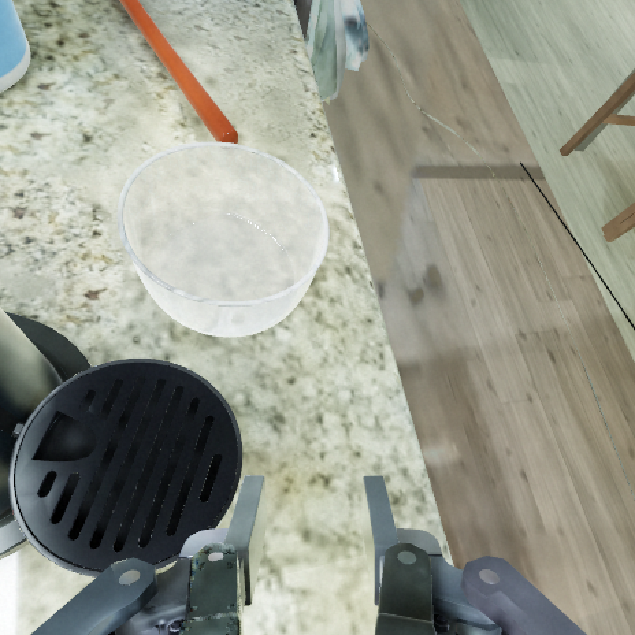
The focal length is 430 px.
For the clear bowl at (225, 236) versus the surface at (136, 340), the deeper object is the clear bowl at (225, 236).
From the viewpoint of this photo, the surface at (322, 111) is 419mm away.
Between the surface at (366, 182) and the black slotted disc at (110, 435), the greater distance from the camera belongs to the surface at (366, 182).
